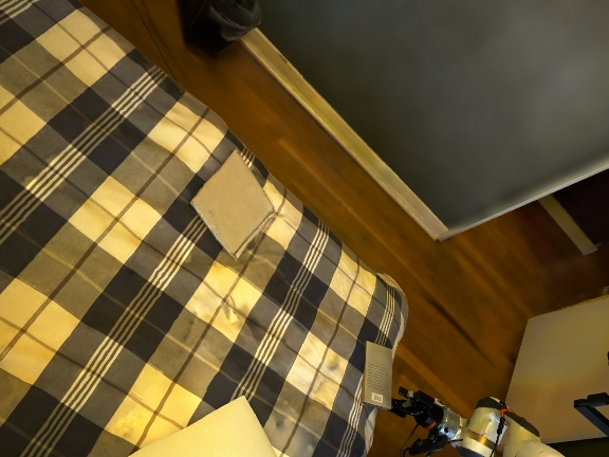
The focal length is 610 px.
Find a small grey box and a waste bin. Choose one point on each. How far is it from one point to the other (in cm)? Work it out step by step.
Small grey box: pixel (376, 373), depth ≈ 168.9 cm
Waste bin: pixel (218, 30), depth ≈ 244.7 cm
Offset in the image plane ≈ 135.2 cm
Depth offset = 244.7 - 168.9 = 75.8 cm
Straight-line distance = √(offset in the image plane² + depth offset²) = √(135.2² + 75.8²) = 155.0 cm
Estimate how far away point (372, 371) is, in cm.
168.0
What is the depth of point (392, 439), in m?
2.517
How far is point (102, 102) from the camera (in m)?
1.401
